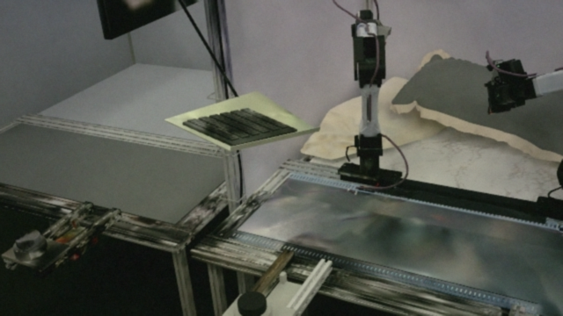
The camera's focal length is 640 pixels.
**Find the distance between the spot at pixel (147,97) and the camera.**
2.89 metres.

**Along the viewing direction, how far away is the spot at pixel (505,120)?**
The spot at pixel (505,120) sits about 2.14 metres away.

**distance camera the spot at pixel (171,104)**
I'd say 2.80 metres.

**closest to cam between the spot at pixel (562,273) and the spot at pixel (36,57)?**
The spot at pixel (562,273).

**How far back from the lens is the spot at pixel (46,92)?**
It's about 2.90 metres away.

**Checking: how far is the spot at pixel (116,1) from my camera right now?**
Maybe 1.43 metres.

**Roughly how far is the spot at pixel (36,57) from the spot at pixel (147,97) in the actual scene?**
0.51 metres

